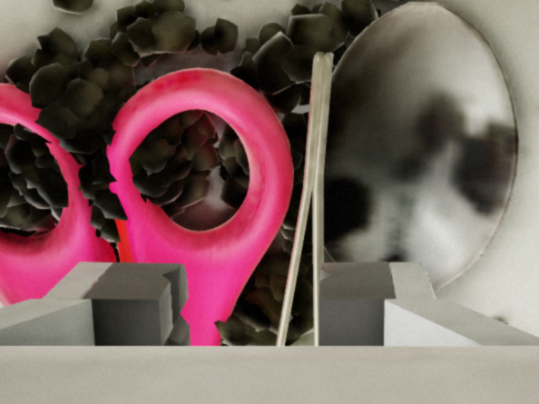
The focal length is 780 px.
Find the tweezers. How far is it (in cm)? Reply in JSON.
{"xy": [314, 171], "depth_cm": 12.1}
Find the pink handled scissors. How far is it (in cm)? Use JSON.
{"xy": [211, 253], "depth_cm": 13.0}
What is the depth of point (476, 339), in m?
0.081
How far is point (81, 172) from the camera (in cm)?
12.5
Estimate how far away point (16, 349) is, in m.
0.062
